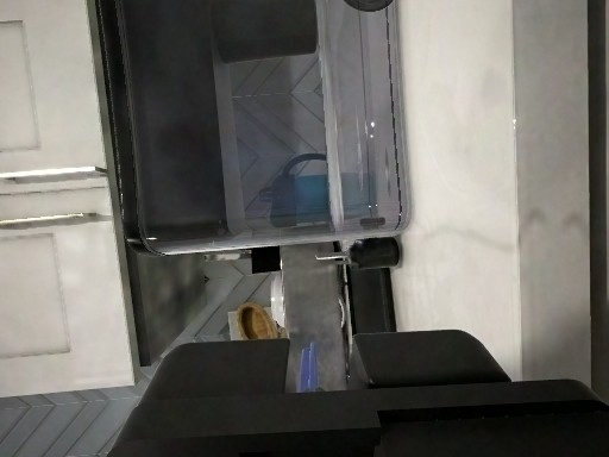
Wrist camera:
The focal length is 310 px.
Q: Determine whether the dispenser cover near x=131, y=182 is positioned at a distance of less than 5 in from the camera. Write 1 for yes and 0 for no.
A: 0
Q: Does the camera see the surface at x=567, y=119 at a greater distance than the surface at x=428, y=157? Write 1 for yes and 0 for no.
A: 0
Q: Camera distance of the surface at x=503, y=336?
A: It's roughly 6.5 in from the lens.
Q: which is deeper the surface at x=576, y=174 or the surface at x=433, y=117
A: My answer is the surface at x=433, y=117.
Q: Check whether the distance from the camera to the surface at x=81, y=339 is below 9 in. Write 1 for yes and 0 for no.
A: 0
